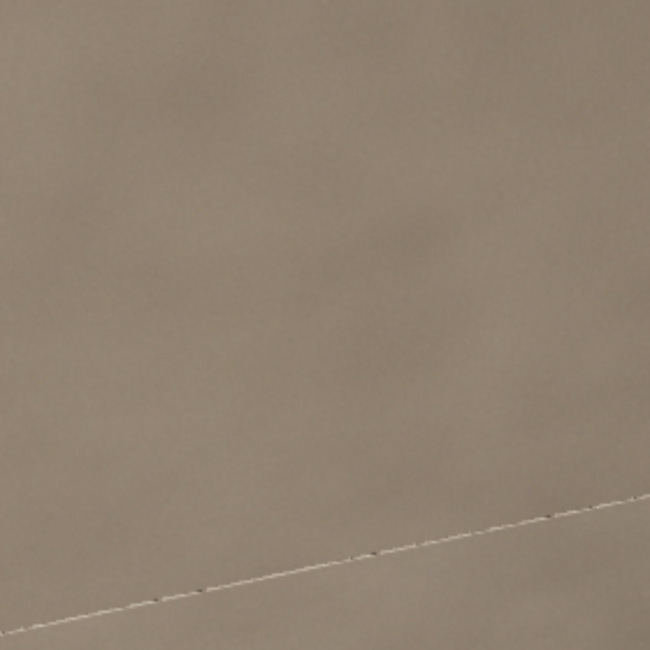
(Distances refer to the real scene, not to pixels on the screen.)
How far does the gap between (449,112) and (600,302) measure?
0.06 m

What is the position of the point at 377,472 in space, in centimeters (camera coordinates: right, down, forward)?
(1.0, 2.9, 36.1)

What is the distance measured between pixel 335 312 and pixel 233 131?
48 mm

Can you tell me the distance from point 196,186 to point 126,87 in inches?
0.95

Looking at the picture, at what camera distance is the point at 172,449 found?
13.29 inches

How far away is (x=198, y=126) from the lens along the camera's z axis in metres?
0.29

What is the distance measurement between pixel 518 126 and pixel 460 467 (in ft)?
0.28

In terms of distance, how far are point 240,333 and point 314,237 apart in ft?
0.07

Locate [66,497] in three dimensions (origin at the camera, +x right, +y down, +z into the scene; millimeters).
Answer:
(-47, 32, 338)

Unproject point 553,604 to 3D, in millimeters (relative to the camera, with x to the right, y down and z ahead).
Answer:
(51, 62, 413)

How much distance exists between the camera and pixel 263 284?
31.5cm

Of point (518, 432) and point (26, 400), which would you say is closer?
point (26, 400)

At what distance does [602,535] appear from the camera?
40.0 centimetres

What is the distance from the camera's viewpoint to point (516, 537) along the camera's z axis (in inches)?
15.37

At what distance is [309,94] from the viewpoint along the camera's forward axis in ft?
0.95

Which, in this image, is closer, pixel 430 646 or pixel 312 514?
pixel 312 514

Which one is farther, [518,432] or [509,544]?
[509,544]

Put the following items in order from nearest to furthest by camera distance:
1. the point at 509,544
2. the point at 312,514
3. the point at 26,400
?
the point at 26,400, the point at 312,514, the point at 509,544

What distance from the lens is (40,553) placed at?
1.137 feet

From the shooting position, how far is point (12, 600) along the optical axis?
35.4 centimetres

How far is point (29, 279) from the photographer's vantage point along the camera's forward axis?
29.8 cm

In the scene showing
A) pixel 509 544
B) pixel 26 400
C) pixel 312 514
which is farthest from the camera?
pixel 509 544

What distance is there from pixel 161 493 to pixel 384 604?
70 millimetres
